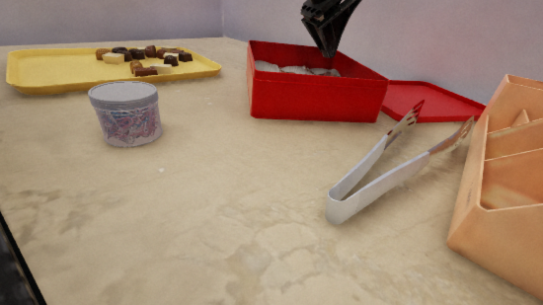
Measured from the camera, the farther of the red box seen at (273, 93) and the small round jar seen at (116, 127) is the red box.
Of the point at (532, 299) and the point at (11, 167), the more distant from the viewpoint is the point at (11, 167).
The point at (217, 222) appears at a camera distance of 179 mm.
